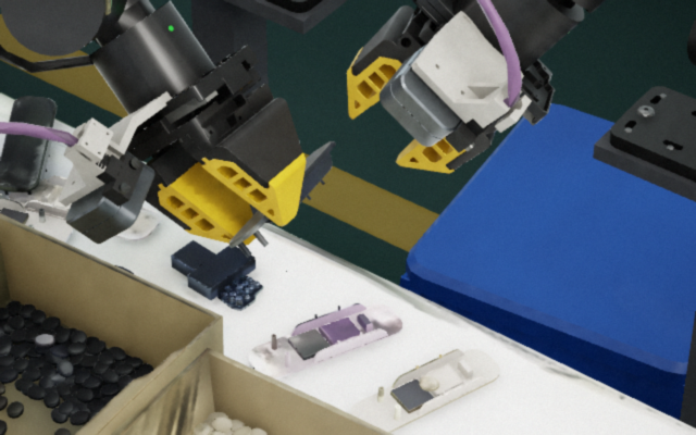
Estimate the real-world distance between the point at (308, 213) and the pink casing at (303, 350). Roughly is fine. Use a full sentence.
The real-world distance between the point at (308, 213) and the pink casing at (303, 350) is approximately 1.3m.
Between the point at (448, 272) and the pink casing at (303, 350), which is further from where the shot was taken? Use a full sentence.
Depth comparison of the pink casing at (303, 350) and the point at (448, 272): the farther is the point at (448, 272).
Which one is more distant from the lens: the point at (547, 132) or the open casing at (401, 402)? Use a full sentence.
Between the open casing at (401, 402) and the point at (547, 132), the one that lies farther from the camera is the point at (547, 132).
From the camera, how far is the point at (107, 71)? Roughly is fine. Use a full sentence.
The range from the camera to the point at (107, 71) is 1.2m.
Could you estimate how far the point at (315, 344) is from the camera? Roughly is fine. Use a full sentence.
In camera coordinates, the point at (315, 344) has a depth of 1.3m.
